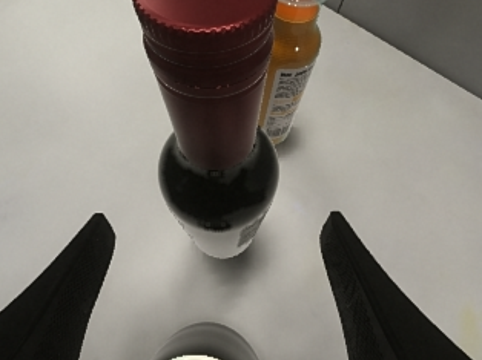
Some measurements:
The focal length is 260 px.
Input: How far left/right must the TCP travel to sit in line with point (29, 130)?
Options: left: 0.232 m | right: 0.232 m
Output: left: 0.232 m
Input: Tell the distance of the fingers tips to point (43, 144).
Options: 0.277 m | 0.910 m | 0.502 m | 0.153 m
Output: 0.277 m
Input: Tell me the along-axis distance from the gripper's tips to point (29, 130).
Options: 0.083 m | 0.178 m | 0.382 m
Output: 0.178 m
